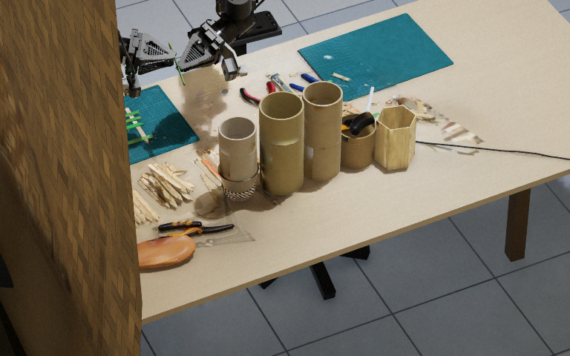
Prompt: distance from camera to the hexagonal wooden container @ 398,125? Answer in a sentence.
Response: The hexagonal wooden container @ 398,125 is at a depth of 14.4 ft.

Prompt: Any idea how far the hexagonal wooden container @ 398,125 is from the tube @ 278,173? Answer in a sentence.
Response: The distance of the hexagonal wooden container @ 398,125 from the tube @ 278,173 is about 1.0 ft.

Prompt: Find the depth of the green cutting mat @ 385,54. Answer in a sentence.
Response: The camera sees the green cutting mat @ 385,54 at a depth of 15.3 ft.

